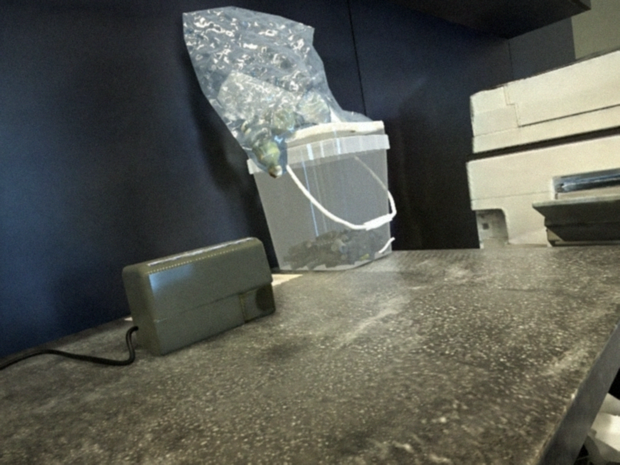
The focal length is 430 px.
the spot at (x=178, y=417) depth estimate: 32 cm.
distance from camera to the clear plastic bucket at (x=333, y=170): 71 cm.
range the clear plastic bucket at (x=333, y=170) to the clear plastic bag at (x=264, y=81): 20 cm.
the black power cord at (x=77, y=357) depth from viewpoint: 49 cm.
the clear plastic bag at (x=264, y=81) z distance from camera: 73 cm.
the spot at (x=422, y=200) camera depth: 134 cm.
